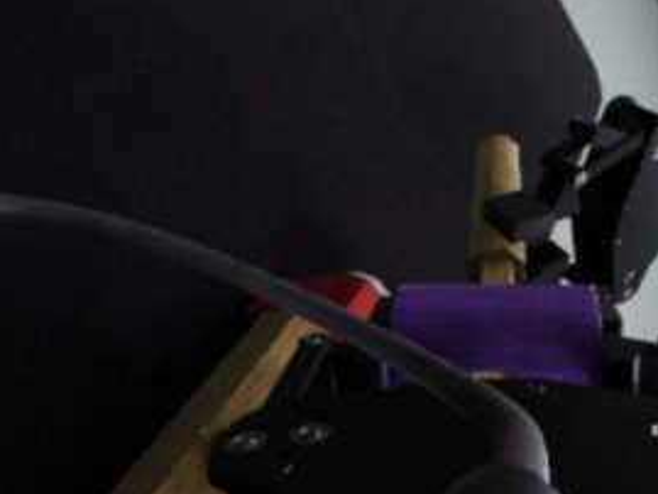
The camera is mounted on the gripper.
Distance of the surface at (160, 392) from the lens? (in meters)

0.27

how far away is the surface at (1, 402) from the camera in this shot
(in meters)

0.24

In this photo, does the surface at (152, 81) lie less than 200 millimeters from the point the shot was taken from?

nope

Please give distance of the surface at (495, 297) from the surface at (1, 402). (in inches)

7

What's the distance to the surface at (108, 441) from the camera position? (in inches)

10

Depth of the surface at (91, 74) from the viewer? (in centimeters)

26

